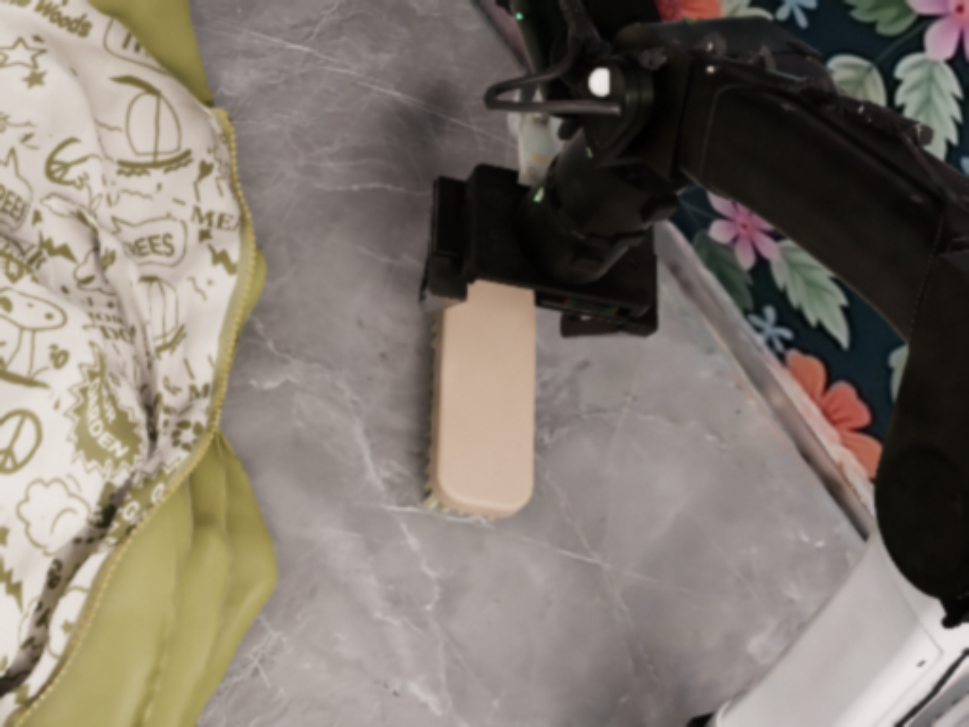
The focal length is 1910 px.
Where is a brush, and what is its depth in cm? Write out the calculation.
Position in the image: (472, 339)
Endpoints: (433, 399), (533, 401)
Apparent size = √((533 − 433)² + (401 − 399)²) = 100 px
Real size ≈ 5.7 cm
Distance = focal length × real size / apparent size = 1910 × 5.7 / 100 = 108.9 cm
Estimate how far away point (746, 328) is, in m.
1.255
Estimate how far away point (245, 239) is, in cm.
103.7
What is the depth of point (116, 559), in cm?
89.9
